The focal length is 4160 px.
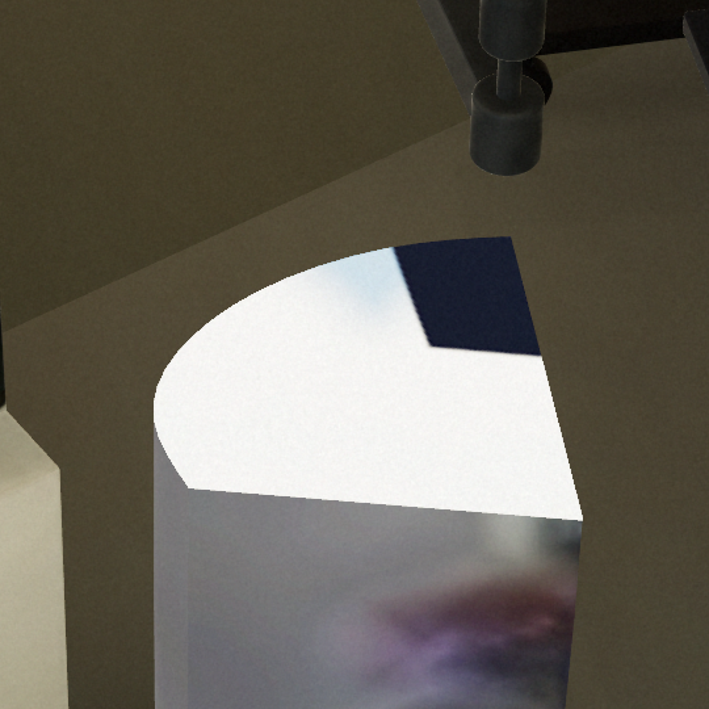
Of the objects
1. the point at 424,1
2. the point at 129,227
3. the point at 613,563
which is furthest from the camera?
the point at 129,227

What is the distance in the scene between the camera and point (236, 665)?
2482 millimetres

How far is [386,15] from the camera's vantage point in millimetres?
3711

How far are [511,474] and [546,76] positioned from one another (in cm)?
124.4

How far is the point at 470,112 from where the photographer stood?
81.99 inches

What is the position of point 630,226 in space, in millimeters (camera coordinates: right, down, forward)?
(234, -108, 3519)

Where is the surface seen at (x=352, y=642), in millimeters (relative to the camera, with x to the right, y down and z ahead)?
(-1, 171, 2459)

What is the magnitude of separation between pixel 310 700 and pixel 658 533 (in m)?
0.814

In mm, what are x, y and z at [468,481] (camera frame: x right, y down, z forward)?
(65, 73, 2389)

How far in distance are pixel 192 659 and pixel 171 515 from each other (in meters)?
0.105

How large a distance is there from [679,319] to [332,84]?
16.06 inches

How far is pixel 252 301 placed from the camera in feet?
8.158

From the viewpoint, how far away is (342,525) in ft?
7.850

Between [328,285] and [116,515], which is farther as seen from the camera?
[116,515]

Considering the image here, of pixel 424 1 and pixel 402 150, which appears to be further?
pixel 402 150

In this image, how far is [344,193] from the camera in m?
3.540

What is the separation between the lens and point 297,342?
2.461m

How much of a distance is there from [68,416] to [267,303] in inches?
34.55

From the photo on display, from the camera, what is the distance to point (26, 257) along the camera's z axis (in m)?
3.473

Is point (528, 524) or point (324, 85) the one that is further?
point (324, 85)

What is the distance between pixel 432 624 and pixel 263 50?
4.286 feet

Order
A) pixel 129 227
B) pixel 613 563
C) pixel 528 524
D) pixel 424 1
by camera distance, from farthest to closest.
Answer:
pixel 129 227
pixel 613 563
pixel 528 524
pixel 424 1

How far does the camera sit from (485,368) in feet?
8.044
